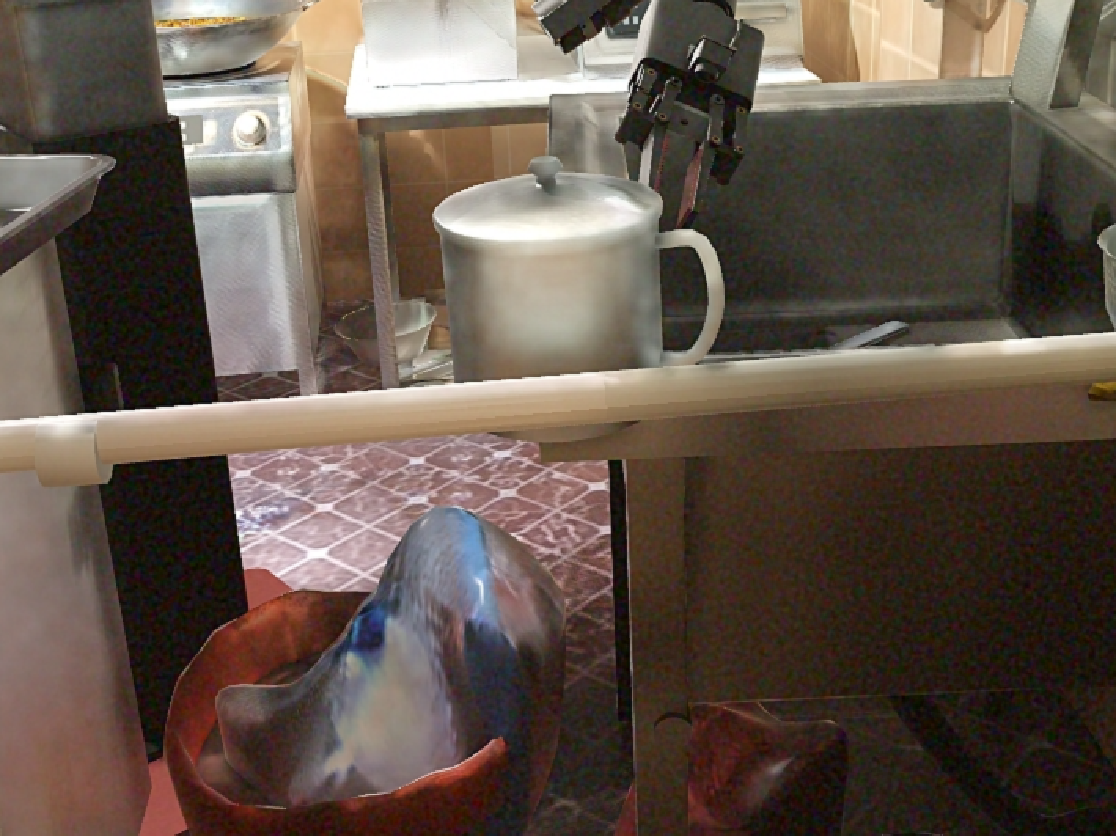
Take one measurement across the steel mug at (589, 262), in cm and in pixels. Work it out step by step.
Physical size ≈ 14.6 cm
Opposite edges: (443, 274), (715, 252)
Size in the image = sqrt((715 - 443)^2 + (274 - 252)^2) = 273 px
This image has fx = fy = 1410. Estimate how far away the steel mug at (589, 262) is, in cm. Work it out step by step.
Distance from the camera = focal length * physical size / size in the image = 1410 * 14.6 / 273 = 75.4 cm
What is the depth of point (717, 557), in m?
0.908
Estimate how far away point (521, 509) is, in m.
2.296
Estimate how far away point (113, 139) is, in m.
1.465
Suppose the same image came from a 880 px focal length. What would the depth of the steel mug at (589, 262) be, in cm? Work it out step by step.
Distance from the camera = focal length * physical size / size in the image = 880 * 14.6 / 273 = 47.1 cm
